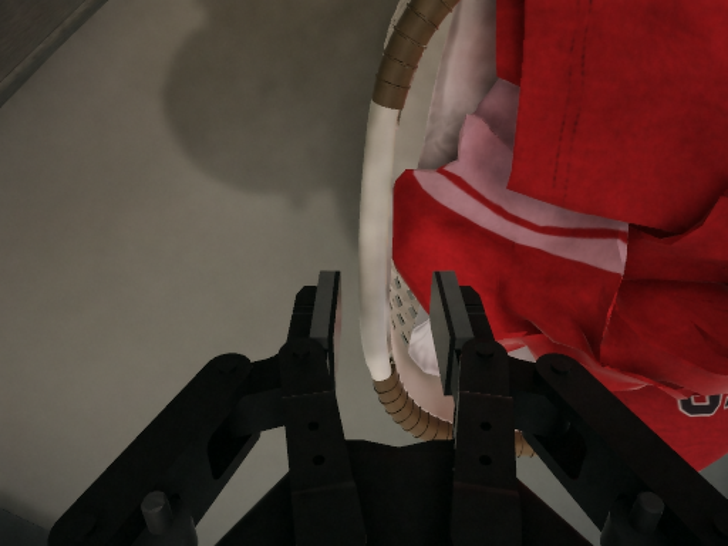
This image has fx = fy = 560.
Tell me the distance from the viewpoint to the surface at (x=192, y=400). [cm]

About 13.3 cm.

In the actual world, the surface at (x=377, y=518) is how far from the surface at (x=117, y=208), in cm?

About 30.0 cm.

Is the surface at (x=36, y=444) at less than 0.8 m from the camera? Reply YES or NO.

YES.

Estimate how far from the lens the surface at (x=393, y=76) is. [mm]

About 171 mm.

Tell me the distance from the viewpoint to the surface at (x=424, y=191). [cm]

About 24.2 cm.

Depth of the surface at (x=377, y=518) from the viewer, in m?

About 0.108 m.

